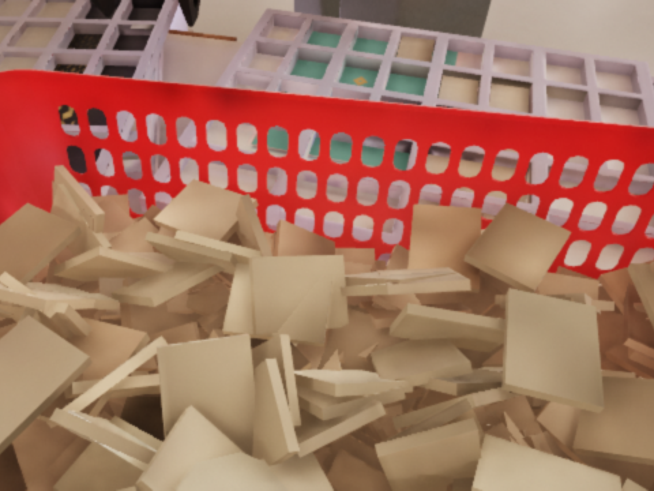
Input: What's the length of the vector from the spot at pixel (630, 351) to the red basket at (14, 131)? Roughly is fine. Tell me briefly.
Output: About 37 cm apart.
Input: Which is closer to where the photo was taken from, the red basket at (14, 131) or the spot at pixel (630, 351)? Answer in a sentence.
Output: I'd say the spot at pixel (630, 351).
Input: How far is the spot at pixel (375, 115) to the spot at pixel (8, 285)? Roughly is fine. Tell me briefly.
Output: Roughly 21 cm in a straight line.
